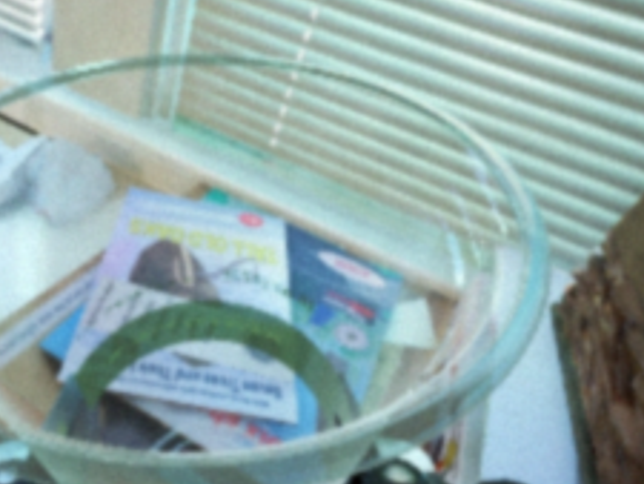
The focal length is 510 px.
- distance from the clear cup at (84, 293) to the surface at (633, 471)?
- 26.0 centimetres
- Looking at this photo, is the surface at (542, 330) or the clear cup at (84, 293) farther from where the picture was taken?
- The surface at (542, 330)
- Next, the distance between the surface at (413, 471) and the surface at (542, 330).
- 31.4 centimetres
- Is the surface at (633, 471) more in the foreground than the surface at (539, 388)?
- Yes
